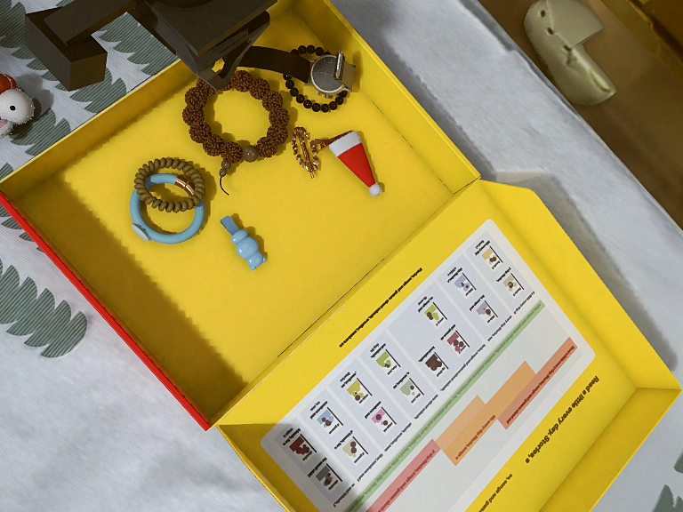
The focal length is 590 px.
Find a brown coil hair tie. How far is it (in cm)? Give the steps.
Position in the image: (196, 198)
Edges: (135, 176), (205, 194)
Size in the image = sqrt((205 - 135)^2 + (194 - 176)^2) = 72 px
Physical size ≈ 6.3 cm
Distance from the camera = focal length * physical size / size in the image = 590 * 6.3 / 72 = 51.6 cm
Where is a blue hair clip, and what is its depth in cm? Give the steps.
Position in the image: (245, 244)
Edges: (223, 218), (261, 264)
Size in the image = sqrt((261 - 223)^2 + (264 - 218)^2) = 60 px
Physical size ≈ 5.5 cm
Distance from the camera = focal length * physical size / size in the image = 590 * 5.5 / 60 = 54.1 cm
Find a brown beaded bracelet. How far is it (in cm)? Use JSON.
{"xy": [272, 139], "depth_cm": 56.7}
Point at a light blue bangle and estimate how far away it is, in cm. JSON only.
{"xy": [196, 225], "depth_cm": 54.3}
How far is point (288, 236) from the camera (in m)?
0.572
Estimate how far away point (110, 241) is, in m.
0.531
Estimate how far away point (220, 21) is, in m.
0.366
